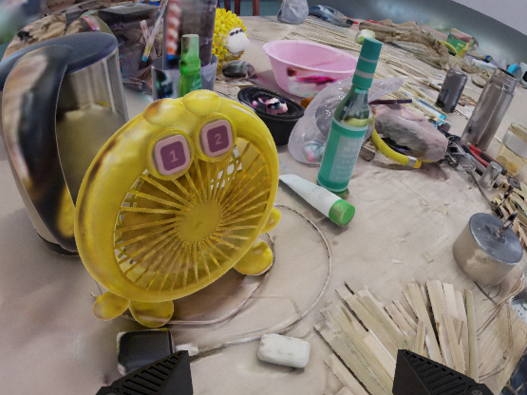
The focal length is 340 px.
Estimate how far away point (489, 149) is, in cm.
76.3
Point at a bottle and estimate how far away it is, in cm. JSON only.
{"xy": [181, 19], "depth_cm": 38.8}
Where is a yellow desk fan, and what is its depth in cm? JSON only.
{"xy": [176, 134], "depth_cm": 21.4}
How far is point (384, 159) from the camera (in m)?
0.617
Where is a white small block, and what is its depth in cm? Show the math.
Pixel: (283, 348)
Edges: (260, 345), (308, 355)
Apparent size = sqrt((308 - 260)^2 + (355 - 345)^2) = 49 px
Real size: about 4.8 cm
Distance = focal length * real size / apparent size = 340 * 4.8 / 49 = 33.3 cm
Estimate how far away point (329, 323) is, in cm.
36.2
